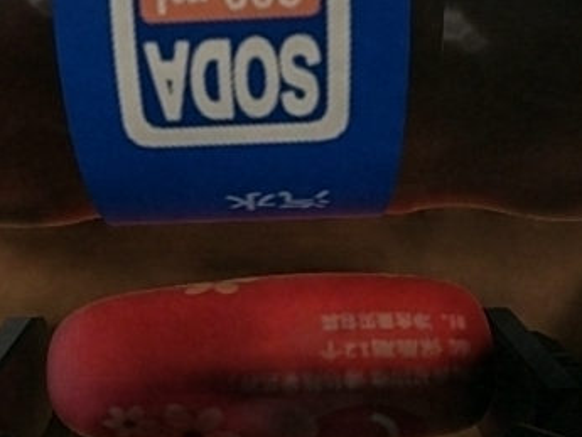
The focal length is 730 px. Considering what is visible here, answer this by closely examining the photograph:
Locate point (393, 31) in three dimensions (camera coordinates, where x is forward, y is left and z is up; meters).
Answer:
(0.089, -0.012, 0.022)

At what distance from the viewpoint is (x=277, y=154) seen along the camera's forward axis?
9.6 centimetres

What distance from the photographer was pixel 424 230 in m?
0.16

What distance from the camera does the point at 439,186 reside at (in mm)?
104

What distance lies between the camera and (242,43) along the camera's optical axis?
3.47 inches

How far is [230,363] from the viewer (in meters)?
0.12

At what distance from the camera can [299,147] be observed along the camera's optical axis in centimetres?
9.5

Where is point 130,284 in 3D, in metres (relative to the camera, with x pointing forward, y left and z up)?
(0.156, 0.035, -0.014)

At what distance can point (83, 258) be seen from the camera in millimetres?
154

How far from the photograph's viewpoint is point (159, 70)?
0.291 feet

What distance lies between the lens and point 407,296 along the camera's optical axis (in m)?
0.13
